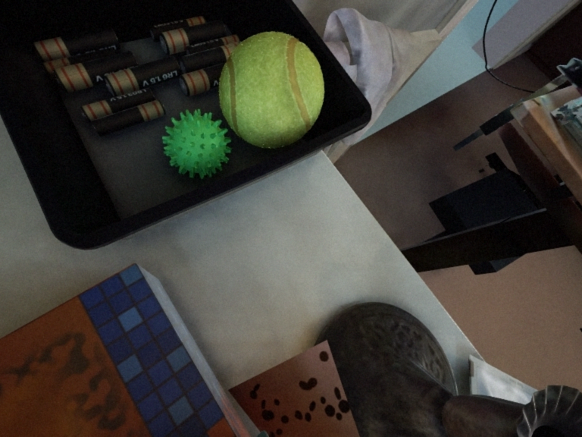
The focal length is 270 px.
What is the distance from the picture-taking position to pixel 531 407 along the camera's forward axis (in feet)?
0.276

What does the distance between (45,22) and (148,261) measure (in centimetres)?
16.3

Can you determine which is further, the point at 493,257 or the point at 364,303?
the point at 493,257

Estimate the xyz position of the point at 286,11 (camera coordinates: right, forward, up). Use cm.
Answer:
(-0.4, 17.6, 13.6)

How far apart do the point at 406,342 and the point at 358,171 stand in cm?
153.4

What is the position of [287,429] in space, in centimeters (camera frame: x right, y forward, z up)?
(-0.3, 12.8, -10.0)

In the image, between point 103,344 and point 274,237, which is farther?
point 274,237

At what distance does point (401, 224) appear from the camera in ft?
5.205

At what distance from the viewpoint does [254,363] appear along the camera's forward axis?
0.145 metres

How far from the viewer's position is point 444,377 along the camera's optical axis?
0.166m

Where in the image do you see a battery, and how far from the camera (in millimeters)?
(142, 72), 166 millimeters

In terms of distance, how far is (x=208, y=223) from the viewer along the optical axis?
0.163 m

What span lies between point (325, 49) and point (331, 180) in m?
0.084

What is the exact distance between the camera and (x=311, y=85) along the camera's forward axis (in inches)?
5.71

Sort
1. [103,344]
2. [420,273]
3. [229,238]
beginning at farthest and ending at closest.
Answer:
[420,273]
[229,238]
[103,344]

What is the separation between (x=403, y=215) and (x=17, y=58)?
1.677 m

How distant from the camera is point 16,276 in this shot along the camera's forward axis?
0.405 ft

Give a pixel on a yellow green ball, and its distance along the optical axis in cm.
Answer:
(282, 107), 14.1 cm

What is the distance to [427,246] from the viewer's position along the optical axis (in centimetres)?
107.3

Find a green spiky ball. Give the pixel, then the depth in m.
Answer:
[208,142], 0.142 m
